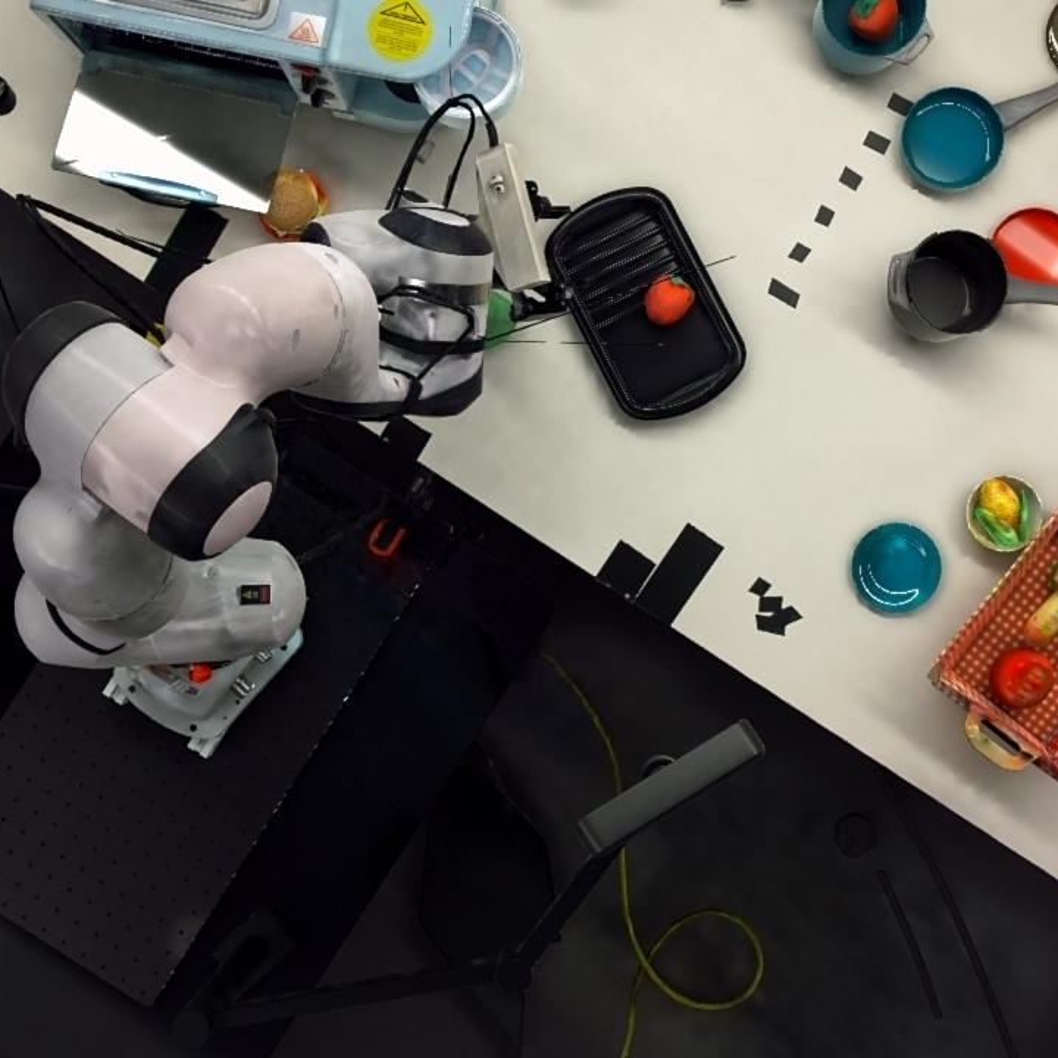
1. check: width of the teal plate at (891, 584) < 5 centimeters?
nope
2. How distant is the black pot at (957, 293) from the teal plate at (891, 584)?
about 33 centimeters
